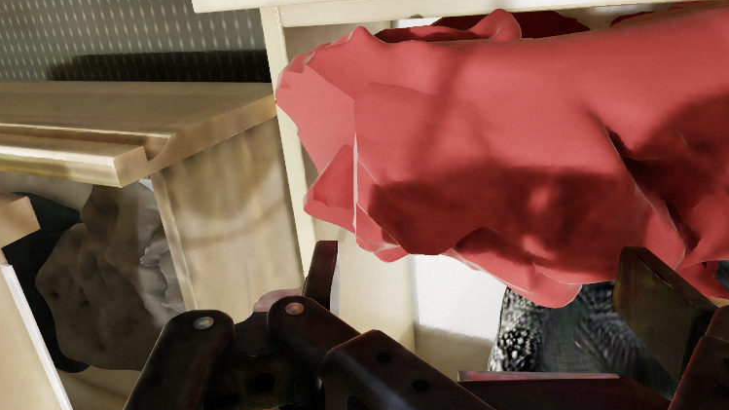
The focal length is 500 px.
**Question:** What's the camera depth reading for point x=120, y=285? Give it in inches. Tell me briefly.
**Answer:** The z-distance from the camera to point x=120, y=285 is 20.6 inches.

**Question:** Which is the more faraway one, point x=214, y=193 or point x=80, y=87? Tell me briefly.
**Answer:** Out of point x=214, y=193 and point x=80, y=87, the one further from the camera is point x=80, y=87.

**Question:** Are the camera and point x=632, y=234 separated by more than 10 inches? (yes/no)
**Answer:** no

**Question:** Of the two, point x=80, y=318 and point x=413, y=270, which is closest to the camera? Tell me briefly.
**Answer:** Out of point x=80, y=318 and point x=413, y=270, closest to the camera is point x=413, y=270.

